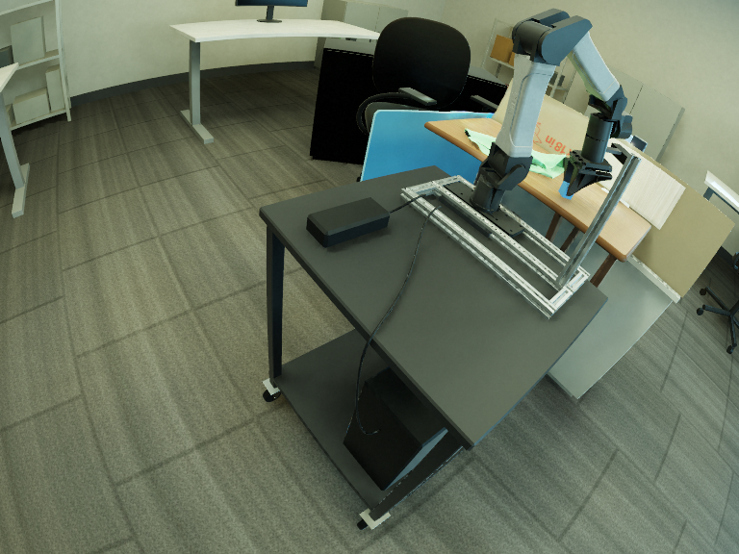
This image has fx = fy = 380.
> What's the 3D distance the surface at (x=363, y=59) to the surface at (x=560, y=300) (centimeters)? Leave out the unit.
178.6
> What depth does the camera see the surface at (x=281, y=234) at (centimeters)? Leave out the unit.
62.5
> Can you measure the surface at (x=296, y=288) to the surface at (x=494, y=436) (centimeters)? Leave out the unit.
92.9
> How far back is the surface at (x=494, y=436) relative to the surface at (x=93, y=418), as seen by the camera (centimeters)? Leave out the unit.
24.9
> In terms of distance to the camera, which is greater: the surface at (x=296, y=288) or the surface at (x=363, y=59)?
surface at (x=363, y=59)
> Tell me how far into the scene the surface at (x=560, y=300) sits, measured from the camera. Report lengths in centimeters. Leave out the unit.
60.2
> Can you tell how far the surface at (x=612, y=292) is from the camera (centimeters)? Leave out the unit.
105.0
